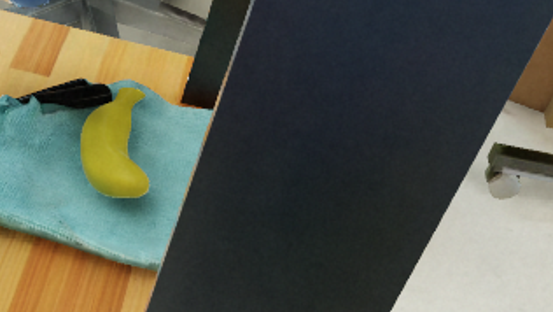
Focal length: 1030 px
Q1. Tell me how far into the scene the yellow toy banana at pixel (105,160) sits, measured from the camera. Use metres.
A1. 0.60

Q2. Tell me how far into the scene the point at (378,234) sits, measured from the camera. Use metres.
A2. 0.32

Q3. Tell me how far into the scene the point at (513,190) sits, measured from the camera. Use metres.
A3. 1.66

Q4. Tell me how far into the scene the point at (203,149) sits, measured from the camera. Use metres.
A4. 0.30

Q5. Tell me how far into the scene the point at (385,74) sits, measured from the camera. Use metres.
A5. 0.28

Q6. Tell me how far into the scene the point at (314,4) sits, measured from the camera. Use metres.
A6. 0.27

